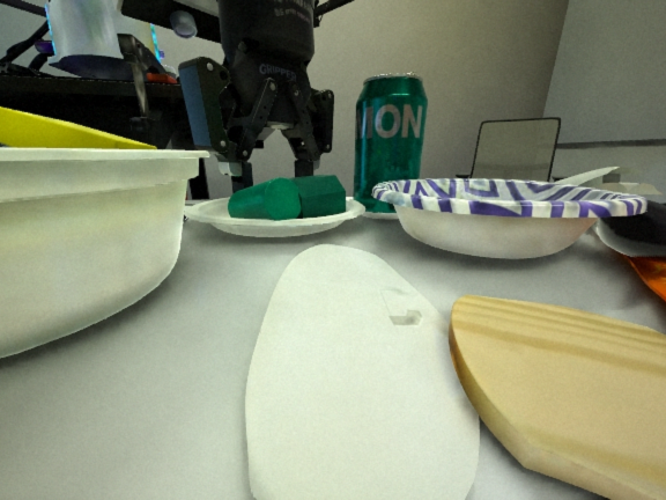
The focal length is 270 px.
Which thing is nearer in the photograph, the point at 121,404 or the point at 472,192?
the point at 121,404

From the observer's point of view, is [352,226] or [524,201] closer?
[524,201]

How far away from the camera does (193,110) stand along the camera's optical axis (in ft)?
0.635

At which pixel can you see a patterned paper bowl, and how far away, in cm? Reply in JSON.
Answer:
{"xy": [434, 218], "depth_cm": 15.4}

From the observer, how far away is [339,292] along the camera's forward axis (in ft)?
0.393

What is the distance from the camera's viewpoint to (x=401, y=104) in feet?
0.752

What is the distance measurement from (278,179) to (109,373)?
0.431 ft

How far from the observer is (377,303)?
0.368 ft

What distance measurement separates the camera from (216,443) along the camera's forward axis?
0.193ft

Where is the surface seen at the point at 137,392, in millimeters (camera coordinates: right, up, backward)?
(-51, -37, -71)

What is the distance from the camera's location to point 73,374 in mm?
77

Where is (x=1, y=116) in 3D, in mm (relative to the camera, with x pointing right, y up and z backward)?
(-93, 38, -77)

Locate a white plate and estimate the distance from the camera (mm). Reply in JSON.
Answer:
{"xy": [207, 212], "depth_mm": 236}

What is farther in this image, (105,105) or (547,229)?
(105,105)

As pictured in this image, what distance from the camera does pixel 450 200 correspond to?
132mm

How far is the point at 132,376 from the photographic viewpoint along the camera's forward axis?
7.7 cm

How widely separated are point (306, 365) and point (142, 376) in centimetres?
4.6

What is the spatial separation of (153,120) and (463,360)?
0.426 m

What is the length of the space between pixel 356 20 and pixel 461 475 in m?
2.198
